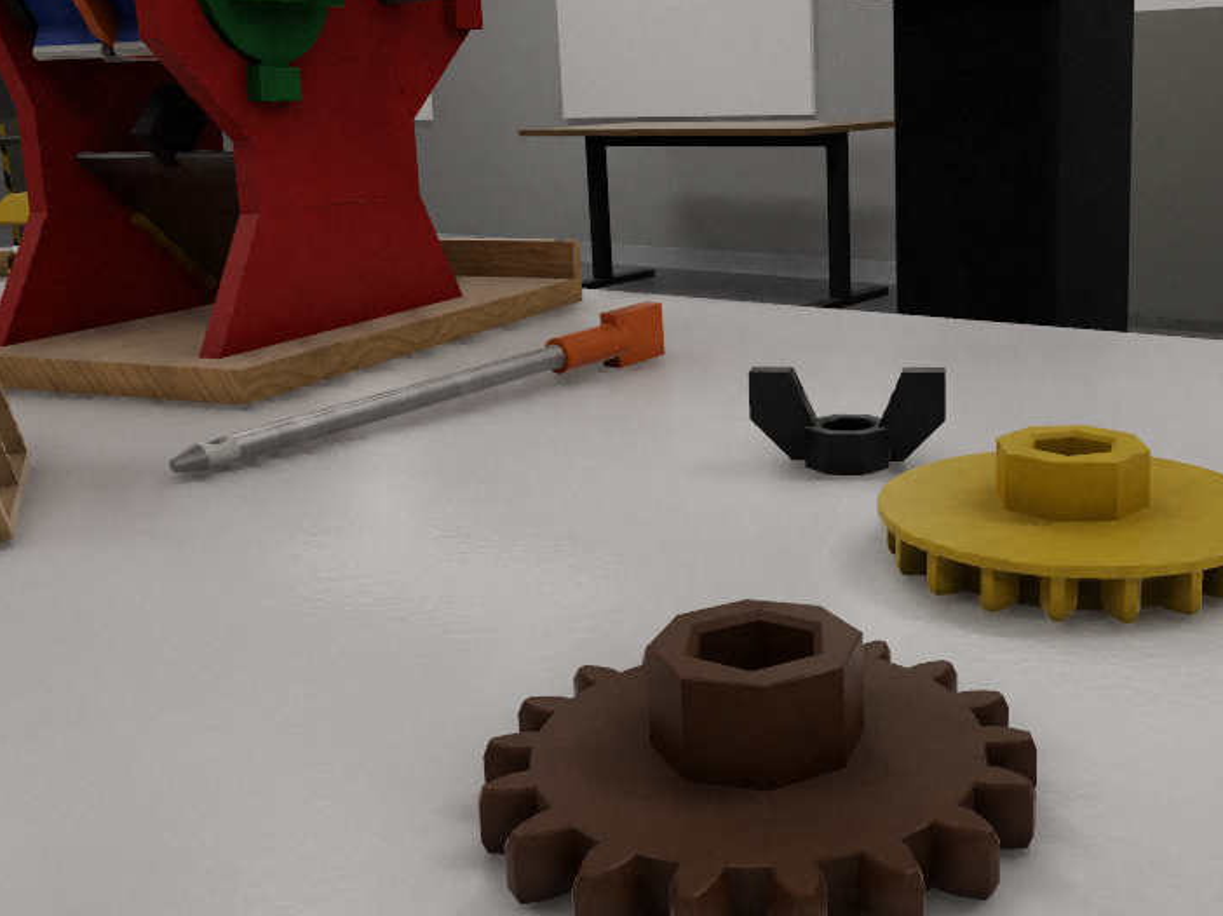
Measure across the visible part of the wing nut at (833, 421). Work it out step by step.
Actual size ~ 5.5 cm
Edge pixels: (752, 421), (943, 421)
Apparent size = 943 - 752 = 191 px
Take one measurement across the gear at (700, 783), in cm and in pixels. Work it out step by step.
Actual size ~ 7.8 cm
Edge pixels: (484, 783), (1036, 783)
Apparent size = 1036 - 484 = 552 px
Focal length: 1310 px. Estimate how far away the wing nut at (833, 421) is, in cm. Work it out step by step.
Depth = focal length * actual size / apparent size = 1310 * 5.5 / 191 = 37.7 cm
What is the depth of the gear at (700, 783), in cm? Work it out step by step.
Depth = focal length * actual size / apparent size = 1310 * 7.8 / 552 = 18.5 cm
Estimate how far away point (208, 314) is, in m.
0.607
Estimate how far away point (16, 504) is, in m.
0.351
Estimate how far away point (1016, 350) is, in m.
0.545
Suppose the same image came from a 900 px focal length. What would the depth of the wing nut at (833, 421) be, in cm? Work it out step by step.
Depth = focal length * actual size / apparent size = 900 * 5.5 / 191 = 25.9 cm
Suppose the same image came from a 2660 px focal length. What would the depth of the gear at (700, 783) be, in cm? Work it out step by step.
Depth = focal length * actual size / apparent size = 2660 * 7.8 / 552 = 37.6 cm
